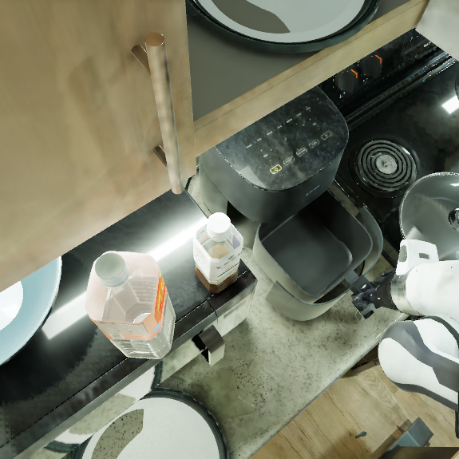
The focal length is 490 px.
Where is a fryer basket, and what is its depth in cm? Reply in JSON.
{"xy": [302, 274], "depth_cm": 112.0}
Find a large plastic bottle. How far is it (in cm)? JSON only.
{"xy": [132, 310], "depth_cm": 53.0}
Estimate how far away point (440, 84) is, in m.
1.360
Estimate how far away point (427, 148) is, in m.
1.267
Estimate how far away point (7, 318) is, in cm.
74.6
